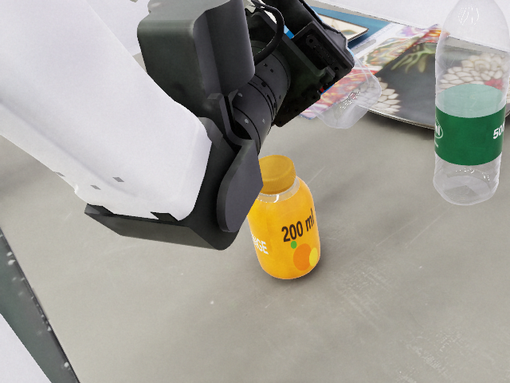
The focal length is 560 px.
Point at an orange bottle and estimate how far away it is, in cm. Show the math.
Location: (276, 250)
Edges: (252, 238), (316, 221)
Apparent size = √((316 - 252)² + (238 - 221)²) = 66 px
Actual size ≈ 6.0 cm
Depth = focal length × actual size / apparent size = 560 × 6.0 / 66 = 50.9 cm
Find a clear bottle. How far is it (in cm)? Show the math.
Location: (483, 55)
Edges: (435, 101), (505, 103)
Apparent size = √((505 - 435)² + (103 - 101)²) = 70 px
Actual size ≈ 6.1 cm
Depth = focal length × actual size / apparent size = 560 × 6.1 / 70 = 48.8 cm
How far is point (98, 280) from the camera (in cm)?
58.7
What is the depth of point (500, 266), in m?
0.502
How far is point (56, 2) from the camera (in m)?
0.195
